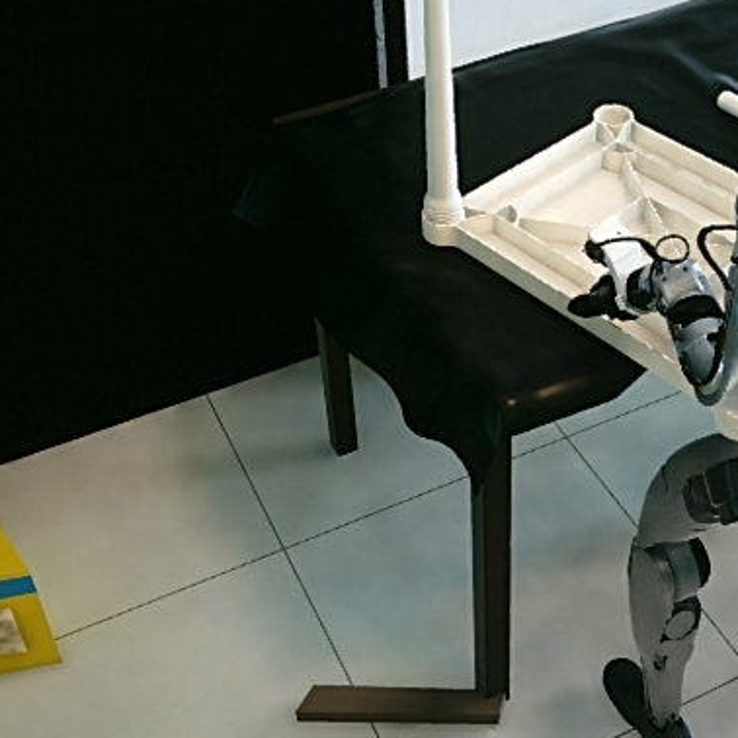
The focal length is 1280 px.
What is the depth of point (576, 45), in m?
2.21
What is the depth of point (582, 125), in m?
2.01
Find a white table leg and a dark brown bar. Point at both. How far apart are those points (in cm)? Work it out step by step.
White table leg: pixel (438, 125), depth ≈ 166.9 cm
Dark brown bar: pixel (399, 701), depth ≈ 203.8 cm
Offset in the image plane ≈ 87.5 cm
Depth offset = 203.8 - 166.9 = 36.9 cm
Total distance = sqrt(offset in the image plane^2 + depth offset^2) = sqrt(87.5^2 + 36.9^2) = 95.0 cm
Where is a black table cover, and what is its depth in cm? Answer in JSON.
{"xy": [403, 293], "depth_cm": 170.8}
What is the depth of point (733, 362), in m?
1.27
